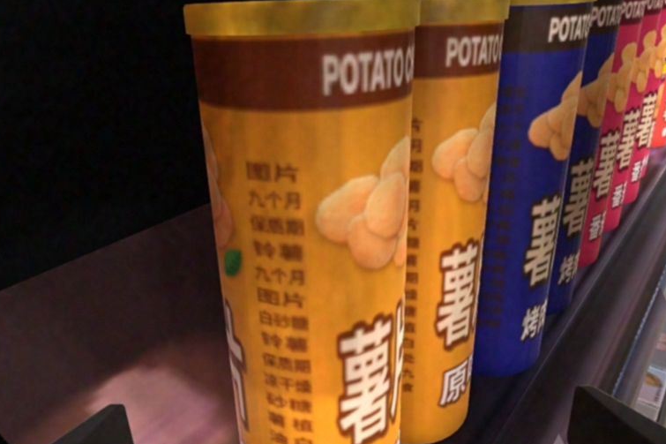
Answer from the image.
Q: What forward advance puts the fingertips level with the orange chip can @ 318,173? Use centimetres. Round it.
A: 6 cm
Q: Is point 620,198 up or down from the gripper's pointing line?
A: down
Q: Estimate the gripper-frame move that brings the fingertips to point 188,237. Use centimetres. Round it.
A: 14 cm to the left / 14 cm down / 36 cm forward
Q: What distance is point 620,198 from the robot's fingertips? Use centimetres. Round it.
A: 45 cm
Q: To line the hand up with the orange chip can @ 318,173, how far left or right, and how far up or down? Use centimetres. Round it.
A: 1 cm to the left / 3 cm up
